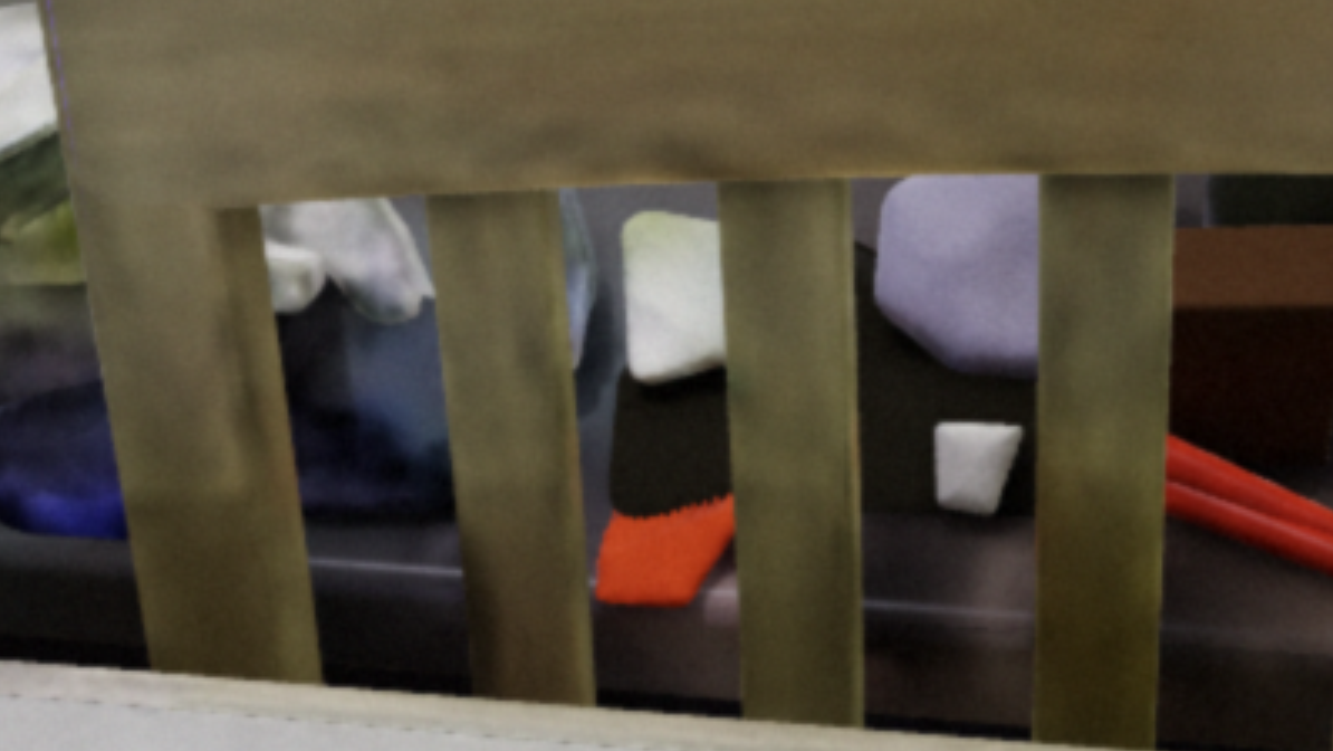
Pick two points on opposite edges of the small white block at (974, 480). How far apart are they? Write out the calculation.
Real size ≈ 3.3 cm
Edges: (972, 512), (978, 426)
Size in the image = sqrt((978 - 972)^2 + (512 - 426)^2) = 86 px
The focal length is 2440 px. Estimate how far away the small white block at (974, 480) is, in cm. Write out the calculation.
Distance from the camera = focal length * real size / size in the image = 2440 * 3.3 / 86 = 93.6 cm
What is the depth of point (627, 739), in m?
0.42
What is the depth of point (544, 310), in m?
0.50
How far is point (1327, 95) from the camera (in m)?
0.44
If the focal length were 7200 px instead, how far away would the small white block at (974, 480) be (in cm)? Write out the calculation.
Distance from the camera = focal length * real size / size in the image = 7200 * 3.3 / 86 = 276.3 cm
